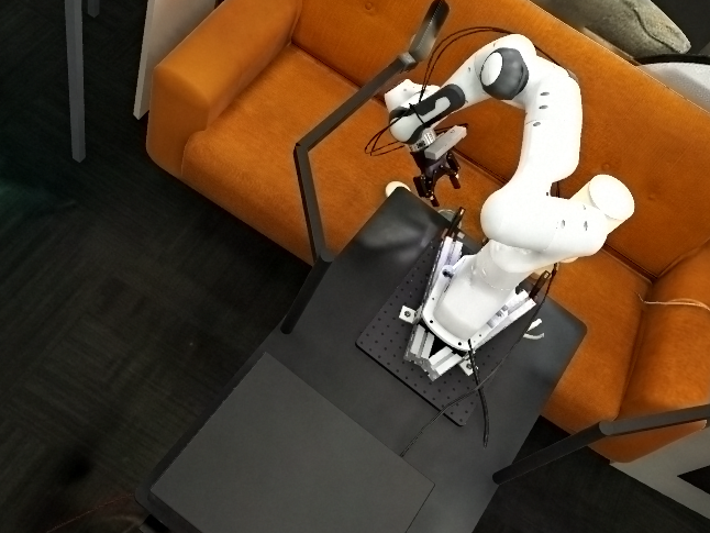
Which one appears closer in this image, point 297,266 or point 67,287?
point 67,287

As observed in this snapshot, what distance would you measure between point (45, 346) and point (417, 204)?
1.193 metres

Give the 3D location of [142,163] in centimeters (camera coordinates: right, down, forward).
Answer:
(-73.3, -35.5, 267.4)

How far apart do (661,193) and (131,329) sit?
166.6cm

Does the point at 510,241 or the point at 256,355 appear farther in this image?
the point at 256,355

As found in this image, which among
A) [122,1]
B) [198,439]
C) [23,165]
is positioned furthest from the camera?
[122,1]

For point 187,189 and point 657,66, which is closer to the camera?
point 657,66

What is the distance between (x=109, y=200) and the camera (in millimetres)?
2574

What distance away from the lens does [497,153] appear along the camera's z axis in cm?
247.1

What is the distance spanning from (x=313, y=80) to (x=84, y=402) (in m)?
1.215

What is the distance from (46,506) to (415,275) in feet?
3.944

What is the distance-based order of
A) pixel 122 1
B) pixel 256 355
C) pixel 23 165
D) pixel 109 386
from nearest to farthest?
pixel 256 355, pixel 109 386, pixel 23 165, pixel 122 1

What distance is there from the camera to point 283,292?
260.6cm

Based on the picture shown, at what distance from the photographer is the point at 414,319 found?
1.788 meters

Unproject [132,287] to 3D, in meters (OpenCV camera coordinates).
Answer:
(-0.708, 0.067, 2.460)

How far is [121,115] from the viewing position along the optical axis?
2.735 meters

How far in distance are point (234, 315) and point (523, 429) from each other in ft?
3.580

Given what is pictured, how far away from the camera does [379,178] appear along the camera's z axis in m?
2.362

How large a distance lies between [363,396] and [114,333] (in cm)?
101.6

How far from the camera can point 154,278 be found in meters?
2.495

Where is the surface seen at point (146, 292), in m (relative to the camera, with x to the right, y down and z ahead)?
(-0.664, 0.084, 2.466)

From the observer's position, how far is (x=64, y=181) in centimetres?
255.7

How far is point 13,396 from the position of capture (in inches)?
86.89
